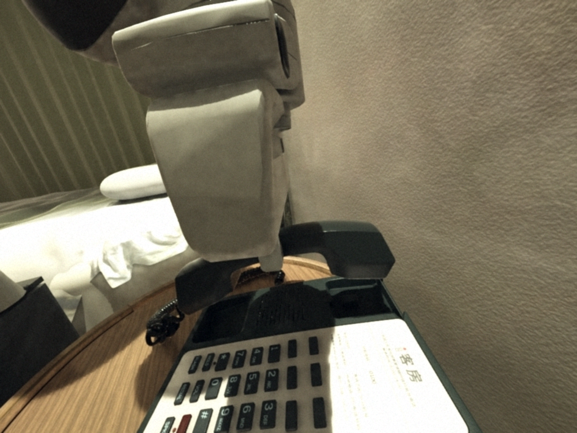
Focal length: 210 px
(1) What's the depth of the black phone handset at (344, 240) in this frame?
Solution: 17.5 centimetres
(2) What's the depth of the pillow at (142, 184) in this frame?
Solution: 90.8 centimetres
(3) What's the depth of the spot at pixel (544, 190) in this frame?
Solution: 14.9 centimetres
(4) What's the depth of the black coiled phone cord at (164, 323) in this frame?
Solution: 20.4 centimetres
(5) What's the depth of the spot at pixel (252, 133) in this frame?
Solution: 7.7 centimetres
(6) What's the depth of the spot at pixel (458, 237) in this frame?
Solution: 21.3 centimetres
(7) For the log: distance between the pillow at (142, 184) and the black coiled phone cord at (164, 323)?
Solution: 90.0 centimetres
